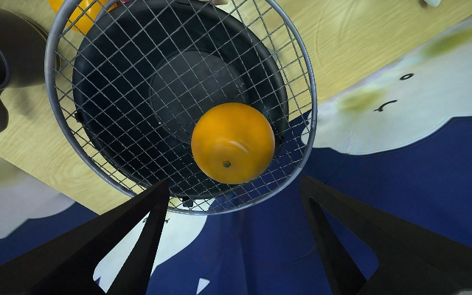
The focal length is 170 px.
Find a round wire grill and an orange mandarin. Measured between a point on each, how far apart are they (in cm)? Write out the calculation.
Round wire grill: at (56, 106), depth ≈ 16.5 cm
Orange mandarin: at (235, 141), depth ≈ 12.4 cm
Gap in the image plane ≈ 17.6 cm
Depth gap = 16.5 − 12.4 = 4.1 cm
Total distance = √(gap in the image plane² + depth gap²) = √(17.6² + 4.1²) = 18.1 cm
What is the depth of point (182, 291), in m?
0.266
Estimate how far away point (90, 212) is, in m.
0.511
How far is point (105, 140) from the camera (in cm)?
20.6
